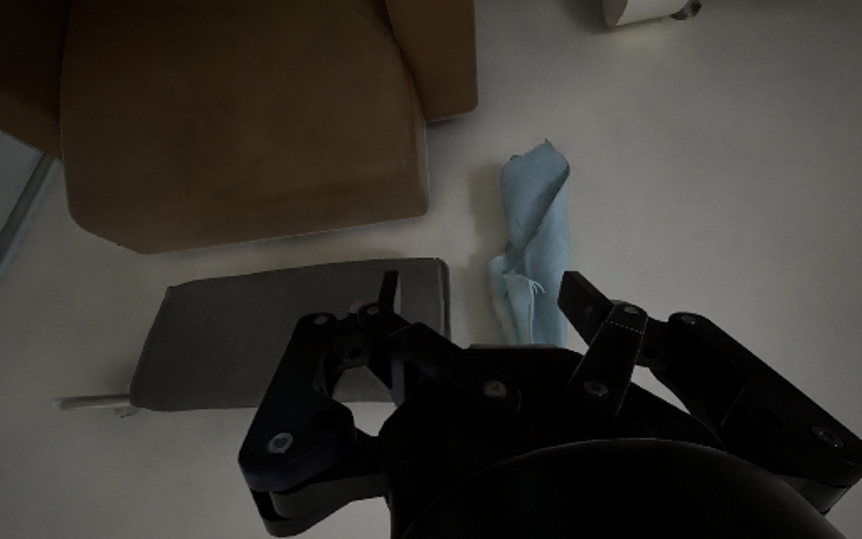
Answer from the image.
I'm trying to aim at the light blue cloth located at column 521, row 312 — tell me the sideways and up/down shift. In cm, please. Number only. Count right and up as positive. Answer: 7.2, -10.1
Give the distance from the end effector fingertips to the surface at column 473, row 29. In cm, please. Number only. Answer: 38.0
The gripper needs to line up with the surface at column 270, row 319; what side-to-side move does that take (cm)? Number only. Positive means right. Answer: -22.7
What depth does the camera see the light blue cloth located at column 521, row 312 at (cm)? Number only. Answer: 32.1
